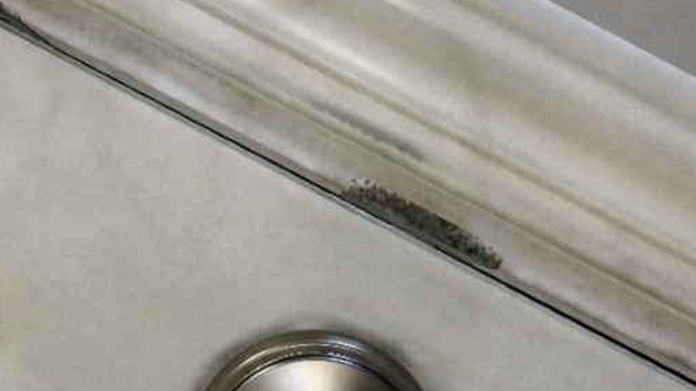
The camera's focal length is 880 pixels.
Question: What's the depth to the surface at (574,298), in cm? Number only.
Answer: 25.4

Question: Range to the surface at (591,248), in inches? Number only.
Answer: 9.4

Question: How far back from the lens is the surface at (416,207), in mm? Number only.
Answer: 246

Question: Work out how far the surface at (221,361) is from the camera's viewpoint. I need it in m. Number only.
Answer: 0.228

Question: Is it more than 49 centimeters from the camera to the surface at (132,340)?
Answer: no

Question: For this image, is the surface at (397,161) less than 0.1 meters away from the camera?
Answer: no

